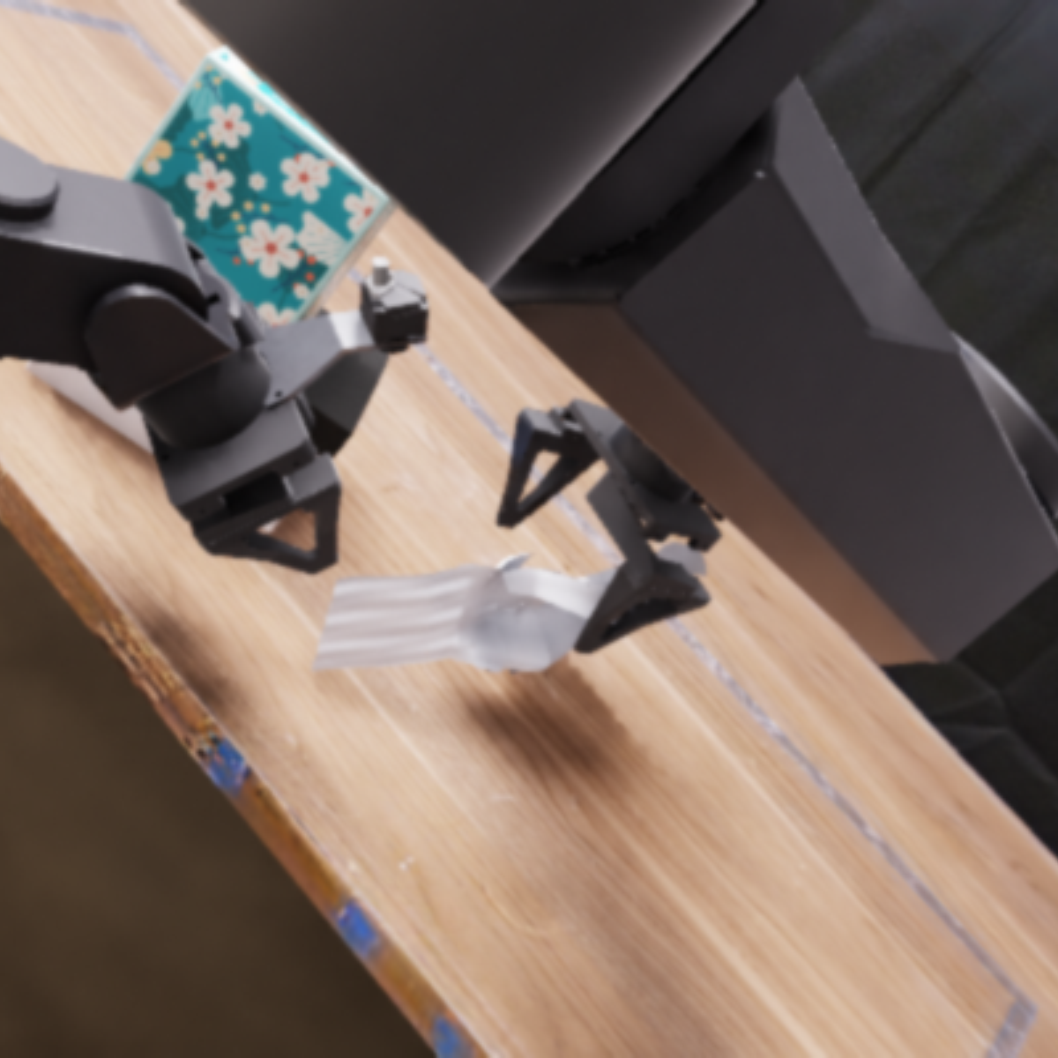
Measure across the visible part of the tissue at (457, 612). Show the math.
Actual span ~ 14.7 cm
Opposite edges: (328, 611), (589, 614)
Span in pixels = sqrt((589 - 328)**2 + (614 - 611)**2) = 261 px
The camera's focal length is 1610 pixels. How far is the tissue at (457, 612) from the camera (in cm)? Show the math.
Depth = focal length * actual span / span in pixels = 1610 * 14.7 / 261 = 90.7 cm
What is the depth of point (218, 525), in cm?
70.9
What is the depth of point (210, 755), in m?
0.785
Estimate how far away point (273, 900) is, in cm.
198.8
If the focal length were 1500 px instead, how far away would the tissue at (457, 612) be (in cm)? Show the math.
Depth = focal length * actual span / span in pixels = 1500 * 14.7 / 261 = 84.5 cm
